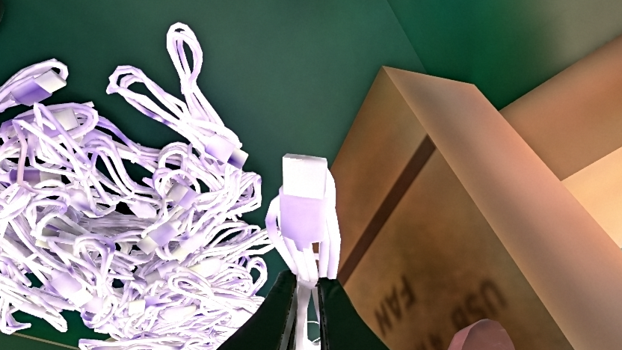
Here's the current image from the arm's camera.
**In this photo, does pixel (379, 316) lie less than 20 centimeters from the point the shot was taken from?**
Nope

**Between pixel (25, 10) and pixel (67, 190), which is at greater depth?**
Pixel (67, 190)

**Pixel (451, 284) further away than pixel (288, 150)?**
Nope

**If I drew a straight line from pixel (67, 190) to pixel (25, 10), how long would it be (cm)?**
10.8 centimeters

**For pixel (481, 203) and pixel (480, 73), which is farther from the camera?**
Pixel (480, 73)

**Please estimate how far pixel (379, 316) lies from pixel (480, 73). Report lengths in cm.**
20.9 centimeters

